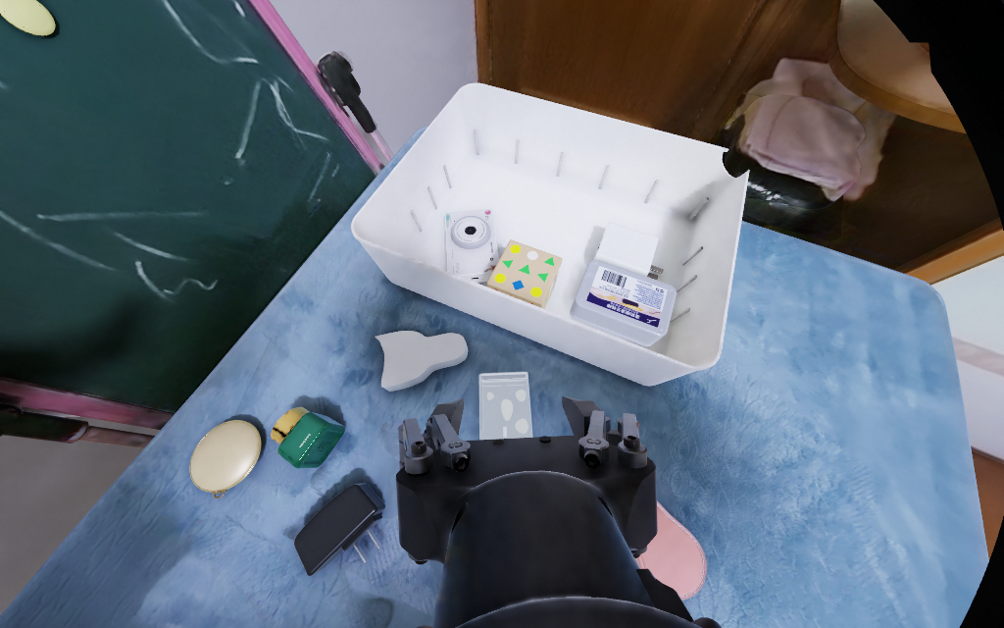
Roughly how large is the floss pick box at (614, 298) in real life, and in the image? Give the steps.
Actual size ≈ 9.0 cm
Edge pixels: (579, 285), (669, 320)
Size in pixels = √((669 - 579)² + (320 - 285)²) = 97 px
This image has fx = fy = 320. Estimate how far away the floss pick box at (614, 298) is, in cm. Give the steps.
Depth = focal length × actual size / size in pixels = 320 × 9.0 / 97 = 29.7 cm
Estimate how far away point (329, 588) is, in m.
0.24
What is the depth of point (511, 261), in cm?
30.2
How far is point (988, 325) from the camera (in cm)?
60.0
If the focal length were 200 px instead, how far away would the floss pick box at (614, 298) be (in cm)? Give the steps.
Depth = focal length × actual size / size in pixels = 200 × 9.0 / 97 = 18.6 cm
